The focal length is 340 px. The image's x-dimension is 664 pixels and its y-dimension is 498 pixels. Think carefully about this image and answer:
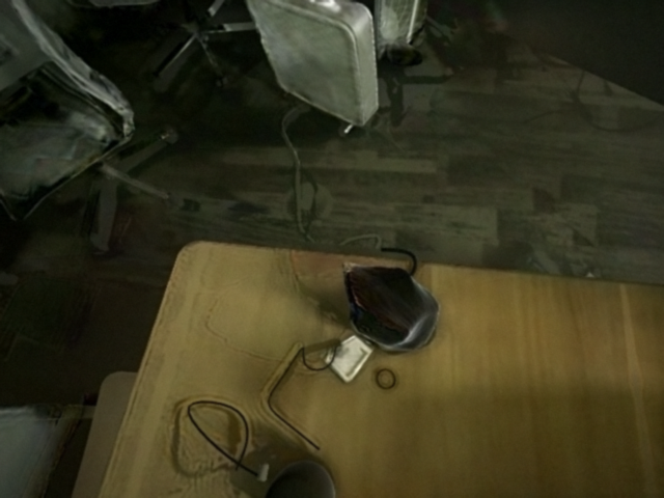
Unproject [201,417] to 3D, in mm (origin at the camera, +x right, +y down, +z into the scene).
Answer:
(-212, 274, 560)

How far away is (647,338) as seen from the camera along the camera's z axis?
0.499m

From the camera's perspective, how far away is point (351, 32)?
3.819ft

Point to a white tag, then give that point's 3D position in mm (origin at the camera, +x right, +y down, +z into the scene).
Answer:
(357, 348), at (41, 160, 556)

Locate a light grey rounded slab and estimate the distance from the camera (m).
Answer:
(315, 71), 1.479 m

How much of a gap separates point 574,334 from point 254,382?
50.1 cm

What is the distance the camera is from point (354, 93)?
56.59 inches

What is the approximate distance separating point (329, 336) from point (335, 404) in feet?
0.338

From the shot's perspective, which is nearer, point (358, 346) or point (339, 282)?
point (358, 346)

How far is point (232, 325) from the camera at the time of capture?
2.000 ft

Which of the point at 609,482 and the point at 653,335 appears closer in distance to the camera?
the point at 609,482

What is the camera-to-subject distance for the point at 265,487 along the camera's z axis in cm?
50.8

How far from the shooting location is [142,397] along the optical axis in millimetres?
587

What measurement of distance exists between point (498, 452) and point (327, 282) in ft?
1.158

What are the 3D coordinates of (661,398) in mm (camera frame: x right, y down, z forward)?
(450, 205, 470)

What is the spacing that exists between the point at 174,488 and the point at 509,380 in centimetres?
53.2

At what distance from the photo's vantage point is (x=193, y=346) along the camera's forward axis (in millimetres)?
607

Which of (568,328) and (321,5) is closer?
(568,328)

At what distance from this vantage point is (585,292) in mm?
536
